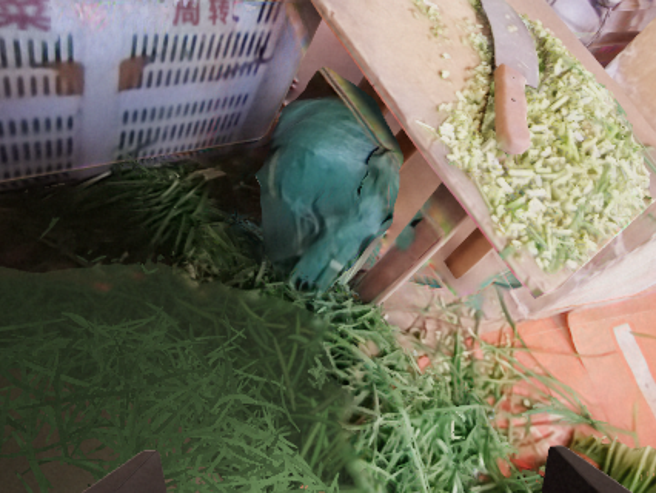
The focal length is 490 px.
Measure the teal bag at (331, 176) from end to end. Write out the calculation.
Physical size ≈ 26.5 cm
Opposite edges: (287, 281), (367, 94)
Size in the image = √((367 − 287)² + (281 − 94)²) = 203 px
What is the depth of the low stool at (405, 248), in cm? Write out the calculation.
Physical size ≈ 4.8 cm
Opposite edges: (395, 238), (421, 264)
Size in the image = √((421 − 395)² + (264 − 238)²) = 37 px
Distance = focal length × physical size ÷ size in the image = 490 × 4.8 ÷ 37 = 63.6 cm
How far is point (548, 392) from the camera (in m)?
0.841
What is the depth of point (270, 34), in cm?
61.5
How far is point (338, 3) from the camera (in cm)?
46.5
